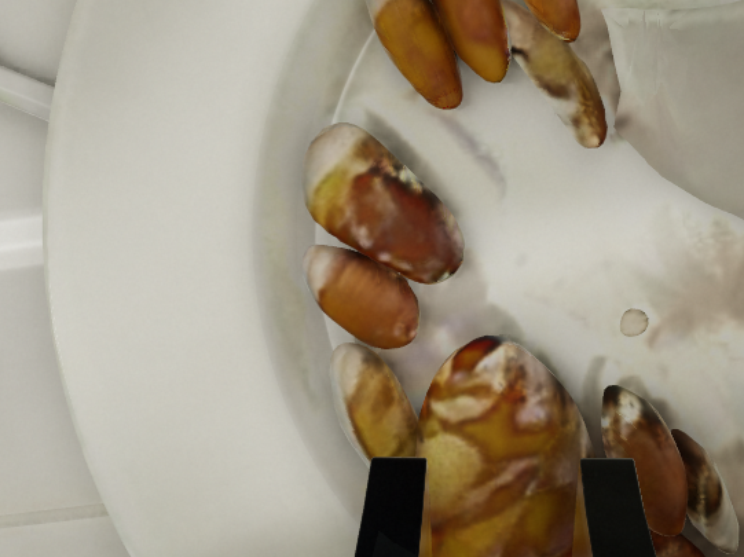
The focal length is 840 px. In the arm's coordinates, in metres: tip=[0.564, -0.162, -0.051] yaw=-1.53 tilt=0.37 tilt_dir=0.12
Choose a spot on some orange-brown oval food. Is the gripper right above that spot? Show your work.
Orange-brown oval food: at (352, 306)
Where the gripper would land: (506, 447)
Offset right in the image: about -0.026 m
Offset up in the image: about 0.023 m
Image right, in the arm's axes = (cos(yaw), sin(yaw)) = (cos(-1.53), sin(-1.53)) = (0.041, -0.999)
Image up, in the arm's axes = (-sin(yaw), cos(yaw)) = (0.999, 0.041)
Move = offset right * image right + offset up * image up = -0.026 * (0.041, -0.999) + 0.023 * (0.999, 0.041) = (0.022, 0.027) m
Target = tip + move = (0.564, -0.162) + (0.022, 0.027) = (0.586, -0.135) m
Distance to move = sqrt(0.022^2 + 0.027^2) = 0.035 m
Lined up (within 0.02 m)? 0.035 >= 0.02, so no
